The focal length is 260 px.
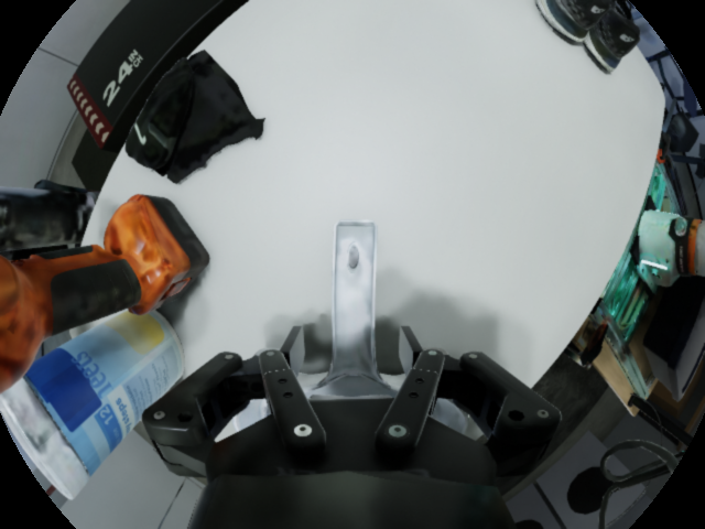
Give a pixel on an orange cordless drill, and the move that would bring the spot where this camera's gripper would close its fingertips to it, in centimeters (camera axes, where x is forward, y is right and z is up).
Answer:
(80, 288), offset (-6.4, -16.5, 3.2)

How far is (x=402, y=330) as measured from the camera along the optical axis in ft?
0.48

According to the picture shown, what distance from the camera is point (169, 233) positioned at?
19.1cm

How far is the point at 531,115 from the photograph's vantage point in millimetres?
216

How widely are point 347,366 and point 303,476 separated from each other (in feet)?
0.59

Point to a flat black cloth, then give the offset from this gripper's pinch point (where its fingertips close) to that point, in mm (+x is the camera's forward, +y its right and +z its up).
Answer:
(215, 125), offset (47, -134, 184)

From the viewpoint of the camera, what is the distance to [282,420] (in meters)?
0.06

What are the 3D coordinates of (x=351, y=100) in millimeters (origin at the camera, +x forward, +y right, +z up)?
(216, -1, 154)

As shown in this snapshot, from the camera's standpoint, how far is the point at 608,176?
0.739ft

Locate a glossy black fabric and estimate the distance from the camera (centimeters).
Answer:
(158,126), 18.0 centimeters

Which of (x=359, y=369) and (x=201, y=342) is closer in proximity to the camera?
(x=359, y=369)

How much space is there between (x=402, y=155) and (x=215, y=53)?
245 millimetres

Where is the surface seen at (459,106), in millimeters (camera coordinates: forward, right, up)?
(216, 108, 159)

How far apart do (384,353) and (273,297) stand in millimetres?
123

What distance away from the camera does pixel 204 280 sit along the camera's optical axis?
0.788 feet

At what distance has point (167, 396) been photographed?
0.230ft

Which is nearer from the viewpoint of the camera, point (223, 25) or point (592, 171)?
point (223, 25)

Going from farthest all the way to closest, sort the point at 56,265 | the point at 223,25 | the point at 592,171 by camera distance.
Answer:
the point at 592,171 → the point at 223,25 → the point at 56,265

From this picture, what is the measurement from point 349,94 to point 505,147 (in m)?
0.17

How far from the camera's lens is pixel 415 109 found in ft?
0.71
